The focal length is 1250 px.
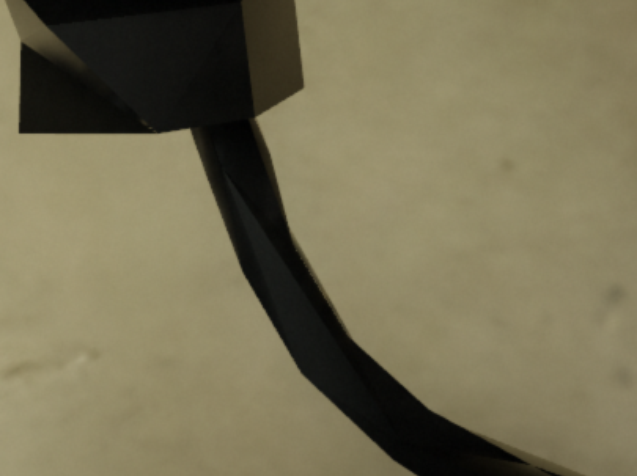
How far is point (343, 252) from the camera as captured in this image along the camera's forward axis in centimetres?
13.6

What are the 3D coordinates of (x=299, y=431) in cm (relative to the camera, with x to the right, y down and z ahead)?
(-0.2, 2.1, 13.4)

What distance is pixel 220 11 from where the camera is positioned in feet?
0.13

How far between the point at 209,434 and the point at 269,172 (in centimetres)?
9.2

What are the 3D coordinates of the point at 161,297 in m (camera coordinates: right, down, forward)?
(-0.017, 0.006, 0.135)

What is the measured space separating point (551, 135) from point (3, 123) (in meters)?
0.06

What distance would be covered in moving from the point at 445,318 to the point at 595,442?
0.068 feet

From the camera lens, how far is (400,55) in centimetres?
13.9

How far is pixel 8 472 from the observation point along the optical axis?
0.436 feet

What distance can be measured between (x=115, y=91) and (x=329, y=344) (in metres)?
0.01

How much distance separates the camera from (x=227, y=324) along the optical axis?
0.443 ft

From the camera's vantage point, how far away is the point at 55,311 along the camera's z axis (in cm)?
13.5

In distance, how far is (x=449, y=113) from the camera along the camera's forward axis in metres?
0.14

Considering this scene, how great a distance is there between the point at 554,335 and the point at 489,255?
1.1 centimetres

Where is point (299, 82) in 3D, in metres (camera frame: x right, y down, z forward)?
(-0.001, -0.006, 0.046)

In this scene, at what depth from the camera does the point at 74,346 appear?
0.441 feet

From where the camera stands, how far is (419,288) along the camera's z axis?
0.14 meters

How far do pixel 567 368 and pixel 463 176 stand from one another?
2.4 cm
